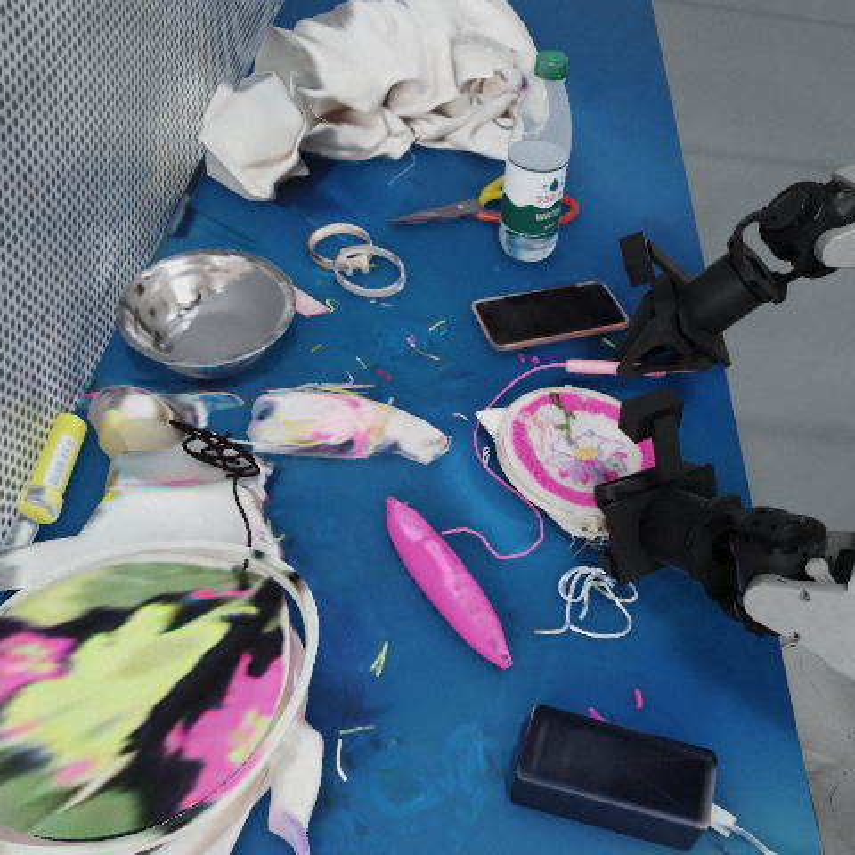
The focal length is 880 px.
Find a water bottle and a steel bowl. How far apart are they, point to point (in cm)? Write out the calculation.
Water bottle: pixel (537, 129), depth ~ 91.0 cm
Steel bowl: pixel (191, 328), depth ~ 87.9 cm
Difference in the image plane ~ 40.2 cm
Depth difference = 91.0 - 87.9 = 3.1 cm
Total distance = sqrt(difference in the image plane**2 + depth difference**2) = sqrt(40.2**2 + 3.1**2) = 40.3 cm
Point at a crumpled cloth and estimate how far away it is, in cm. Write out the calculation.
Location: (417, 43)
Edges: (281, 45), (529, 45)
Apparent span = 529 - 281 = 248 px
True span ~ 30.9 cm
Distance from the camera = focal length * true span / apparent span = 880 * 30.9 / 248 = 109.6 cm
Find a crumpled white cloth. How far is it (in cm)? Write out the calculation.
Location: (239, 143)
Edges: (199, 136), (304, 136)
Apparent span = 304 - 199 = 105 px
True span ~ 12.8 cm
Distance from the camera = focal length * true span / apparent span = 880 * 12.8 / 105 = 107.3 cm
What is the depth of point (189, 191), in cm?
102.2
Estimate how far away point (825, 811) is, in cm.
113.6
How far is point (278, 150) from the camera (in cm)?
105.6
